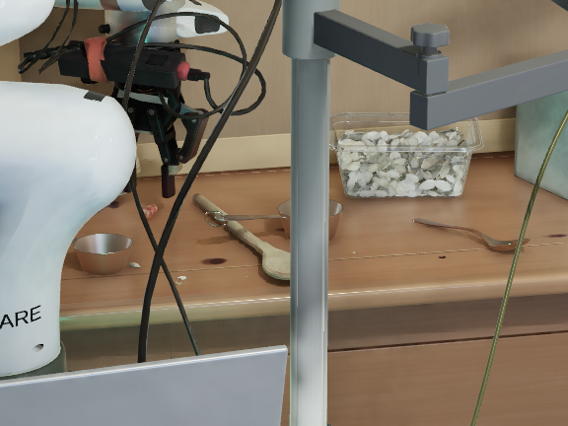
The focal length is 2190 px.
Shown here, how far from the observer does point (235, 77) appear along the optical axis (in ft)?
8.429

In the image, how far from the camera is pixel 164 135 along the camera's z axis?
241.1 cm

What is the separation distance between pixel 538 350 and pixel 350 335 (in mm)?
212

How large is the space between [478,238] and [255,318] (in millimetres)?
268

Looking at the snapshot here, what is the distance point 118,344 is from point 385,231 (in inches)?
12.98

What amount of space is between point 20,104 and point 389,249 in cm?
62.1

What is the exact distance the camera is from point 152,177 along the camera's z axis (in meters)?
2.586

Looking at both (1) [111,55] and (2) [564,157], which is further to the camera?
(2) [564,157]

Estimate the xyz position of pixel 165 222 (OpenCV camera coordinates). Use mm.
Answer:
(-132, 10, 2439)

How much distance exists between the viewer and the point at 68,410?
4.428 ft

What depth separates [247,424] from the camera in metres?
1.400

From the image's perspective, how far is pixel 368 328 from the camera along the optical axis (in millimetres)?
2329

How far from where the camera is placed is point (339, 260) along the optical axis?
2.321m

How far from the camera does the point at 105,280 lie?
2.273 meters

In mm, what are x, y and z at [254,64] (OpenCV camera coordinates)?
(-25, -126, 1867)

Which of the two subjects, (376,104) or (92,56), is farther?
(376,104)

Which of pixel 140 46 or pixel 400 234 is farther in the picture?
pixel 400 234
